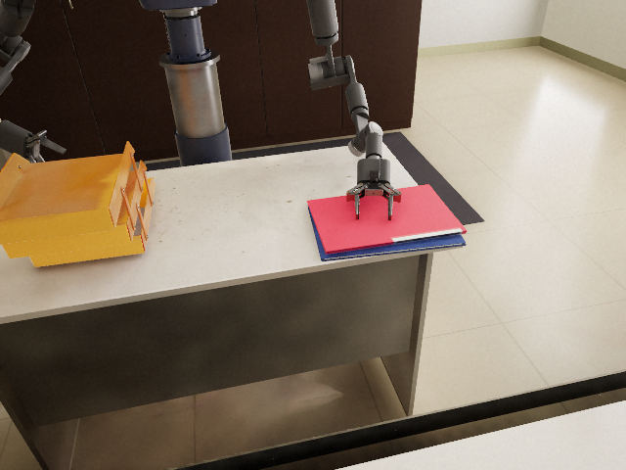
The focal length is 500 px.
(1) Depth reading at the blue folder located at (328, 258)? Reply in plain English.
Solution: 1.16 m.
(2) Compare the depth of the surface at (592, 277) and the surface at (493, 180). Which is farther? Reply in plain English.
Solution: The surface at (493, 180), I'd say.
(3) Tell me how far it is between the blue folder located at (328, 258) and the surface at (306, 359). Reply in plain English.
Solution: My estimate is 0.41 m.
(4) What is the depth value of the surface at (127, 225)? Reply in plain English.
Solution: It's roughly 1.06 m from the lens.
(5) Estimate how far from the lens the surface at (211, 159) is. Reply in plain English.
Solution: Depth: 1.66 m.
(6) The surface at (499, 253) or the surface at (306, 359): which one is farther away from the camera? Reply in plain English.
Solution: The surface at (499, 253) is deeper.
